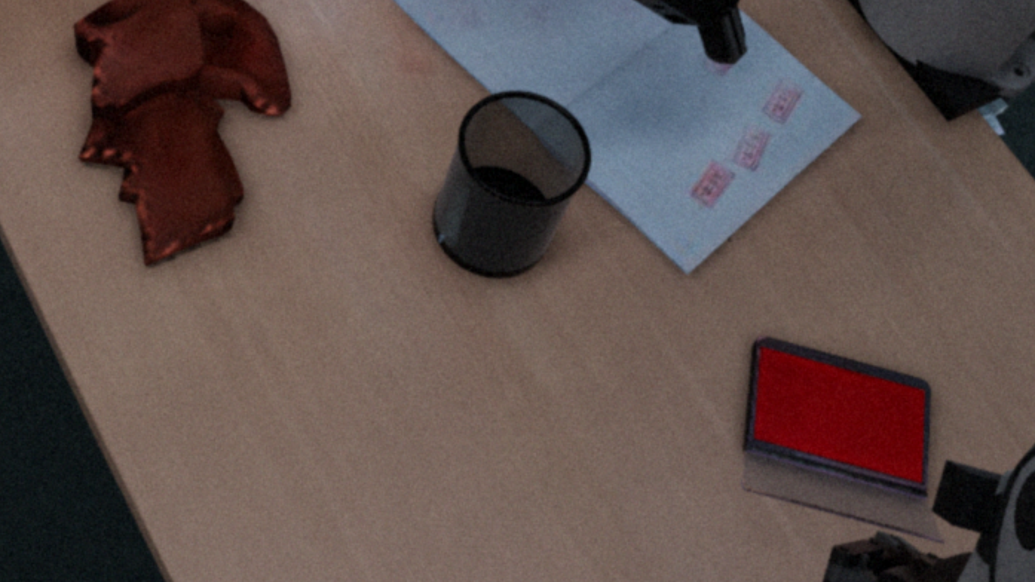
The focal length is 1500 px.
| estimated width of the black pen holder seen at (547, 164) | 8 cm |
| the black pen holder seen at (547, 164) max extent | 13 cm |
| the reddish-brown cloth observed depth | 98 cm |
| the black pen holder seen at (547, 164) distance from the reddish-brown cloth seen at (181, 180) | 24 cm |
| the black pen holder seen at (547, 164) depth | 101 cm |
